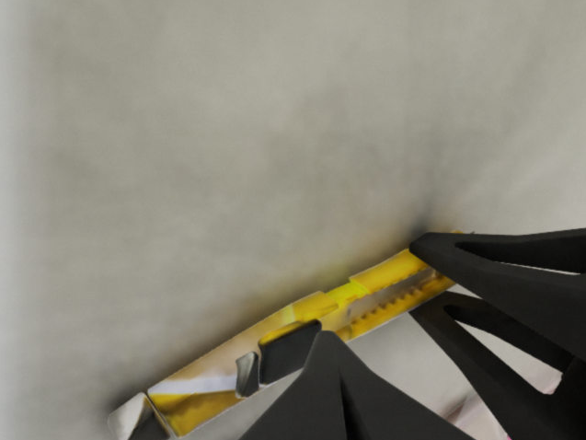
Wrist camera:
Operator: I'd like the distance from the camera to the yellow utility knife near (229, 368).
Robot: Roughly 14.9 cm from the viewpoint.
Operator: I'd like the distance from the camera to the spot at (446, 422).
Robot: Roughly 8.7 cm from the viewpoint.
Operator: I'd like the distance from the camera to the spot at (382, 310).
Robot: Roughly 18.6 cm from the viewpoint.
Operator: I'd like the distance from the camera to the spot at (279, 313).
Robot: Roughly 16.5 cm from the viewpoint.
